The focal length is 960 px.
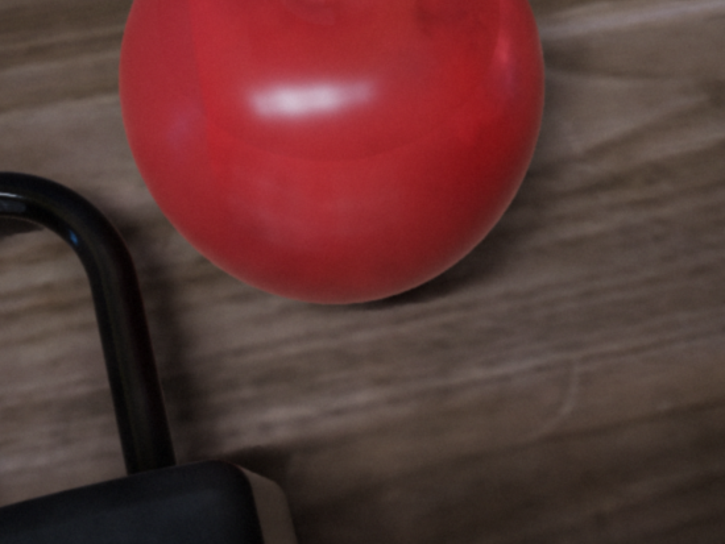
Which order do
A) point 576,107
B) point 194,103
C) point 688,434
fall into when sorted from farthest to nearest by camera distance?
point 576,107, point 688,434, point 194,103

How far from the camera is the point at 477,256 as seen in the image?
0.21 meters

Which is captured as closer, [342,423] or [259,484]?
[259,484]

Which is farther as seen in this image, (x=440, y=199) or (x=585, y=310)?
(x=585, y=310)

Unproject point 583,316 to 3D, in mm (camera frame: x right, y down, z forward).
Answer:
(47, 10, 204)

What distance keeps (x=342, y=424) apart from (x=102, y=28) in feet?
0.36

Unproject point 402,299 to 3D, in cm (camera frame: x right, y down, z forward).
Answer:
(0.9, 0.6, 20.5)

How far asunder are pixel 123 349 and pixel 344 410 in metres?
0.05

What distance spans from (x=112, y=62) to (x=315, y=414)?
0.10m

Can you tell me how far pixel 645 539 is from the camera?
0.19m

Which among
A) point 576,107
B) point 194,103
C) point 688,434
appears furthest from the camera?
point 576,107

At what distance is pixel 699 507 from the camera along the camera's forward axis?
0.625ft

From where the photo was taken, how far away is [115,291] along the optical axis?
0.18 meters

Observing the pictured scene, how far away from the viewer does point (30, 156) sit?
0.22m

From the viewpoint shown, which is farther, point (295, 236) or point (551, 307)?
point (551, 307)

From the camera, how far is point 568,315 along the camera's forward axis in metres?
0.20

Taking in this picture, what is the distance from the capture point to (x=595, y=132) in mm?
219

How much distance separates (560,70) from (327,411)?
0.318ft

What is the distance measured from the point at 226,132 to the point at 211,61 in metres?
0.01

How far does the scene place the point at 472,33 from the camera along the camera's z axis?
147 mm

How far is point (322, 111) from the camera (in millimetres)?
141

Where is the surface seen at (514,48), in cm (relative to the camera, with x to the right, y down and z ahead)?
(2.4, -3.5, 15.3)

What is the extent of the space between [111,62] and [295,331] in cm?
7.9
